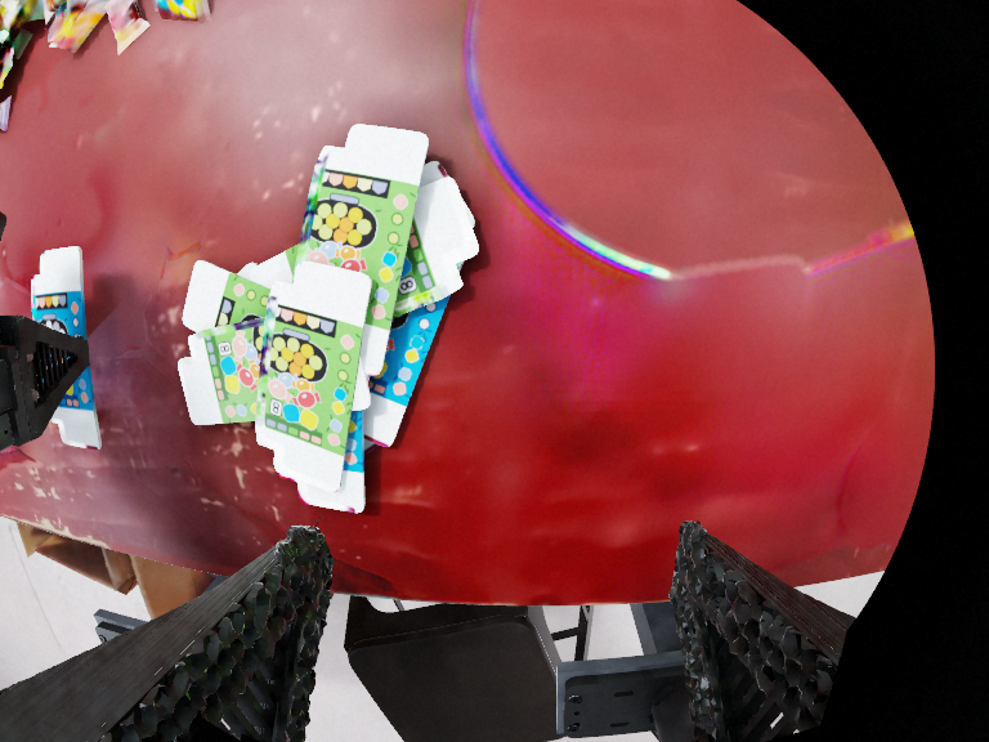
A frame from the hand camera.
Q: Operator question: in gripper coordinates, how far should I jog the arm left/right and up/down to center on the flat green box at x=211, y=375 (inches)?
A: Left: 6.9 in and down: 1.8 in.
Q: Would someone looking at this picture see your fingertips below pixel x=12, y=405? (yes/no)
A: Yes.
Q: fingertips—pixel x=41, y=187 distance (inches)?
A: About 17.3 in.
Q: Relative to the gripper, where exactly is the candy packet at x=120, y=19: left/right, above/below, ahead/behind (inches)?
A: Left: 10.6 in, up: 8.0 in and forward: 9.6 in.
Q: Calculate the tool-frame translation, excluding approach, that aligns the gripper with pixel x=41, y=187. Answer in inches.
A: Left: 14.2 in and up: 3.6 in.
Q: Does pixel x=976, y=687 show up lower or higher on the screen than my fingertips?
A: Lower.
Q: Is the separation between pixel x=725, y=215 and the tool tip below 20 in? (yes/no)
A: Yes.
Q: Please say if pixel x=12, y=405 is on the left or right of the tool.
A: Left.
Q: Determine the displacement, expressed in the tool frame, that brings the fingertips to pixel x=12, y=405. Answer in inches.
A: Left: 9.8 in, down: 0.6 in and forward: 3.1 in.
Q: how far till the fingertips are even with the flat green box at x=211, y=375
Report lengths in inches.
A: About 7.0 in.
